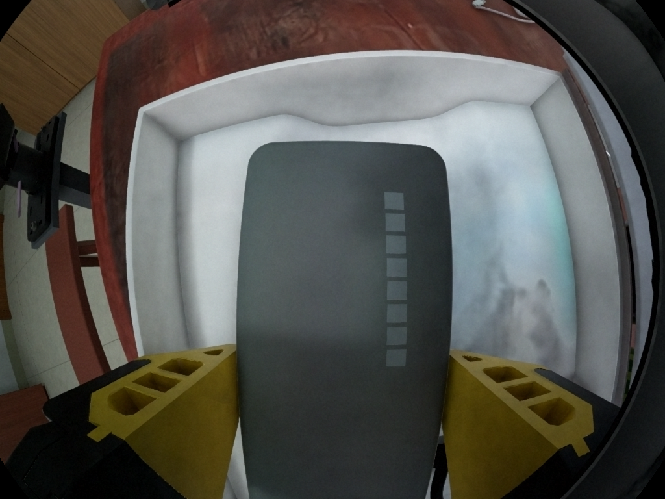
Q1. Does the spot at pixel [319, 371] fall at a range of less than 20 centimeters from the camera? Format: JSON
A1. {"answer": true}

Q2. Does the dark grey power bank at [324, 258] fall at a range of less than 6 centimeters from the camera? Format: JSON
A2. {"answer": false}

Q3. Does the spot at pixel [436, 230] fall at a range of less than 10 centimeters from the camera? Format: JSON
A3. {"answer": true}

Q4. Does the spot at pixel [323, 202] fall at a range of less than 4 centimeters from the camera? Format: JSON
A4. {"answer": false}

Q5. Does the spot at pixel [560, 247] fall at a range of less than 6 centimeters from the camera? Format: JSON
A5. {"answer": false}

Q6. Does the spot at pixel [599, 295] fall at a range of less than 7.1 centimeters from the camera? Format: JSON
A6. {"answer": false}

